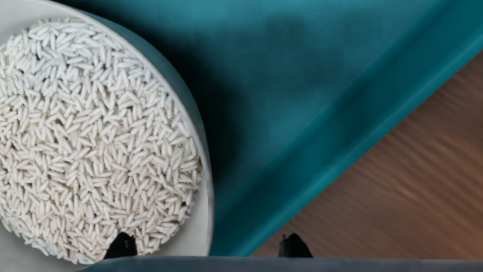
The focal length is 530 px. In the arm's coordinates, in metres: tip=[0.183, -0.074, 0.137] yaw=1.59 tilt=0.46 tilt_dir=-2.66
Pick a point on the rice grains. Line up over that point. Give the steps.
Rice grains: at (156, 145)
Going straight down, the gripper lands at: (245, 147)
Offset right in the picture ≈ -0.028 m
Offset up in the picture ≈ 0.005 m
Picture right, in the arm's axes = (cos(yaw), sin(yaw)) = (cos(1.59), sin(1.59)) = (-0.019, 1.000)
Picture up, in the arm's axes = (-sin(yaw), cos(yaw)) = (-1.000, -0.019)
Move = offset right * picture right + offset up * picture up = -0.028 * (-0.019, 1.000) + 0.005 * (-1.000, -0.019) = (-0.004, -0.028) m
New position = tip + move = (0.183, -0.074) + (-0.004, -0.028) = (0.179, -0.102) m
Length of the move = sqrt((-0.004)^2 + (-0.028)^2) = 0.028 m
Lined up already (within 0.02 m)? 0.028 >= 0.02, so no
